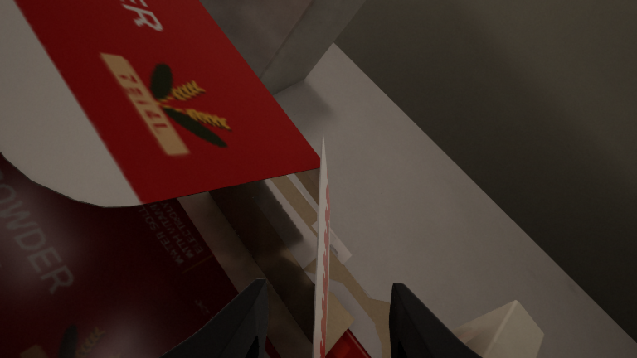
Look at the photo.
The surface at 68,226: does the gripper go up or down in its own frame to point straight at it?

down

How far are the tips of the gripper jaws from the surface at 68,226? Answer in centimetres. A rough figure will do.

approx. 19 cm

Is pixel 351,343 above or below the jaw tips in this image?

below

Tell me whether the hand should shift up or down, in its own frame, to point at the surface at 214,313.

down

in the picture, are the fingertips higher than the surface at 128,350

yes

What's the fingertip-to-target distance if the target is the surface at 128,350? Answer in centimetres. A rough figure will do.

approx. 15 cm

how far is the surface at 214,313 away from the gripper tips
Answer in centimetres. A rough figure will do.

approx. 16 cm

